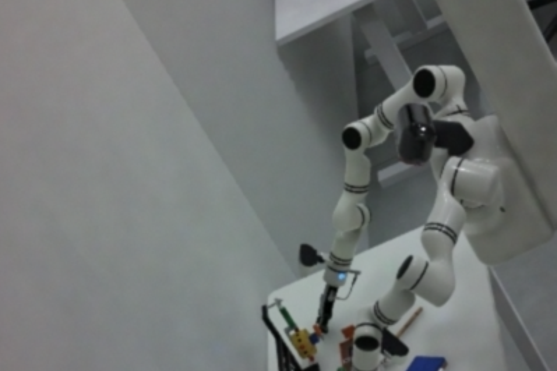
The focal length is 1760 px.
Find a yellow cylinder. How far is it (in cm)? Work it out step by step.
Location: (296, 338)
Edge pixels: (300, 330), (312, 354)
Size in the image = sqrt((312 - 300)^2 + (354 - 330)^2) = 27 px
True size: about 6.6 cm
Depth = focal length * true size / size in the image = 1760 * 6.6 / 27 = 430.2 cm
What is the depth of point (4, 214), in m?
3.321
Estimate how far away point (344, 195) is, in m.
4.213
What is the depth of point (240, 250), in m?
4.662
